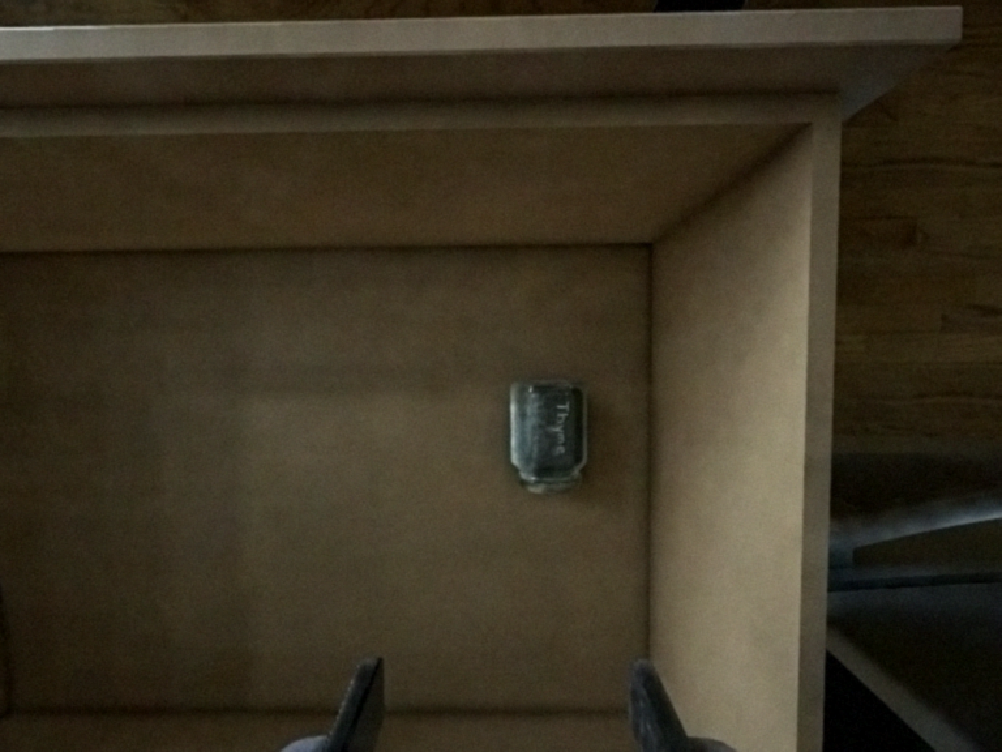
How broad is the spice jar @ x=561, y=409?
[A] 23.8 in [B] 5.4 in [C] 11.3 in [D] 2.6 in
[D]

